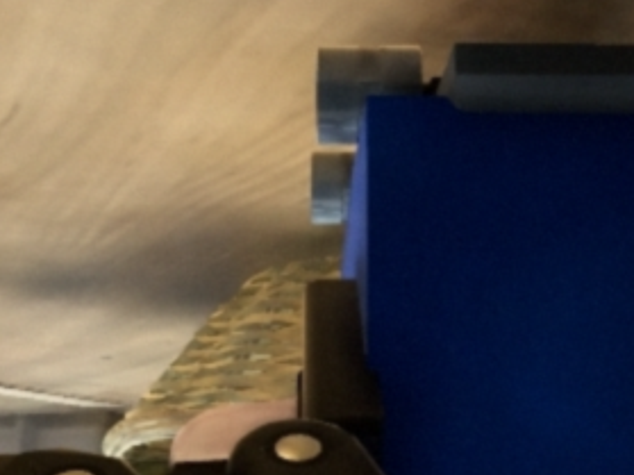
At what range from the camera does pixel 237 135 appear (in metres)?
0.265

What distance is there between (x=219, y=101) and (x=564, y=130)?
0.113 m

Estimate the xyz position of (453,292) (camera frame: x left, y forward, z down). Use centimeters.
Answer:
(-1.3, 13.7, 0.5)

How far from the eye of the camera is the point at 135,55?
222 mm

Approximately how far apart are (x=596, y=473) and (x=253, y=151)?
0.500 ft

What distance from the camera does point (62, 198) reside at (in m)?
0.330

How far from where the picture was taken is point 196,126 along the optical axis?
10.25 inches

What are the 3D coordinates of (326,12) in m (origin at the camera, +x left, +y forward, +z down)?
(-0.001, 0.198, -0.032)

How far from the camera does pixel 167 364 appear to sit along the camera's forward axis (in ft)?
2.291

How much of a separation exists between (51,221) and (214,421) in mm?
234

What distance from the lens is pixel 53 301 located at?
0.499 m

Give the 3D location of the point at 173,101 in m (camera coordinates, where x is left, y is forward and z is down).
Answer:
(0.025, 0.245, -0.024)

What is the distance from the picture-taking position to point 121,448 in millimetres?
353

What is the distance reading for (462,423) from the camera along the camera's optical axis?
0.135m

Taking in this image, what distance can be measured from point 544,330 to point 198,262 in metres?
0.274

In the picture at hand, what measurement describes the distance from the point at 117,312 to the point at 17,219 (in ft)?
0.543

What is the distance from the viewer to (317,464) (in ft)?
0.377
